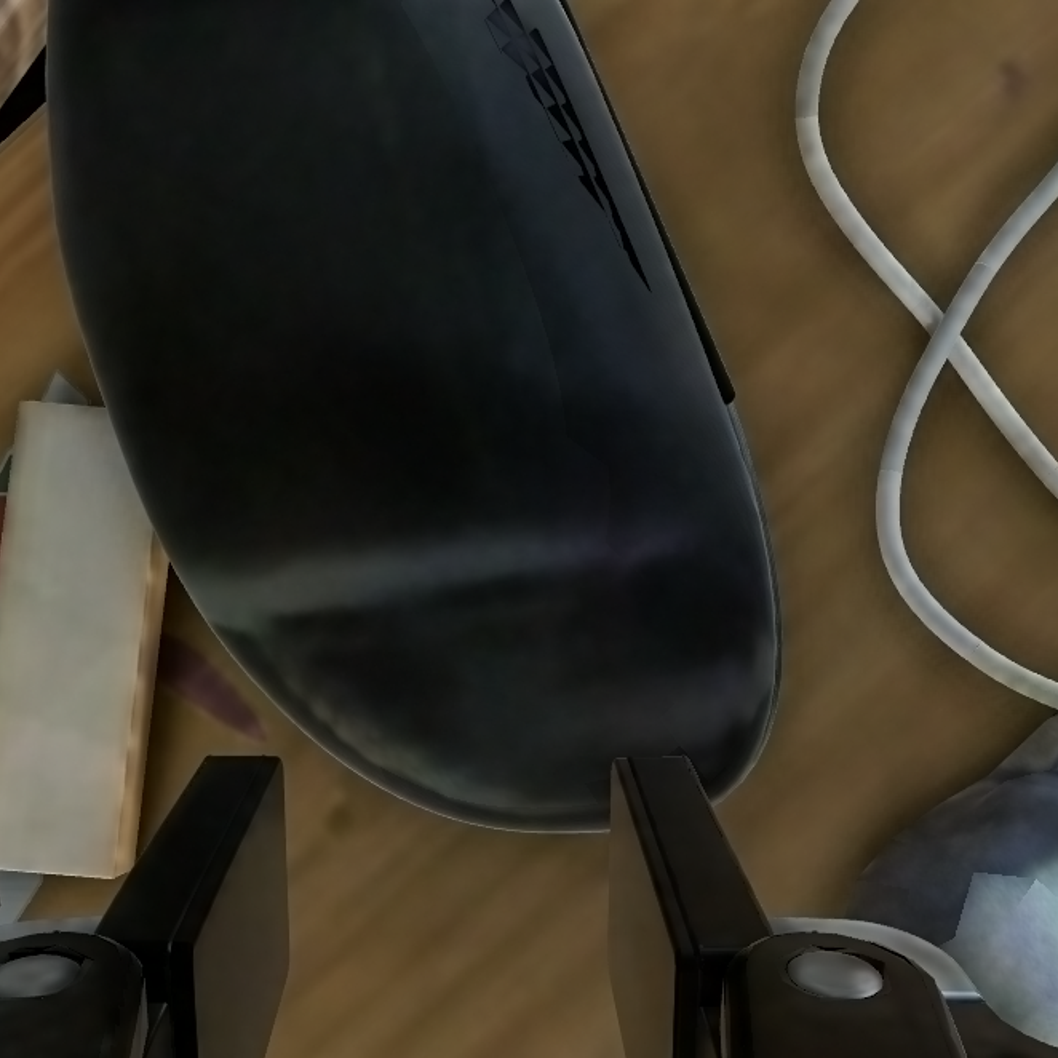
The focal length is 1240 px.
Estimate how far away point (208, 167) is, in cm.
15.8
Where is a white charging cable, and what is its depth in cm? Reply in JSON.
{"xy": [993, 256], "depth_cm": 19.8}
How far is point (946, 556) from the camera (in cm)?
20.2
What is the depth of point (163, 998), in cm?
7.6
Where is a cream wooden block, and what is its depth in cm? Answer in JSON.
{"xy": [91, 758], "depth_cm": 19.6}
